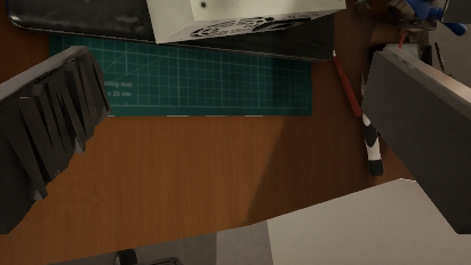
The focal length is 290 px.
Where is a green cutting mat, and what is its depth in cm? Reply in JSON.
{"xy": [274, 87], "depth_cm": 36.9}
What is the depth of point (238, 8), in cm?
21.1
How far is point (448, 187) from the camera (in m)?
0.054
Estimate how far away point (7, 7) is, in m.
0.216
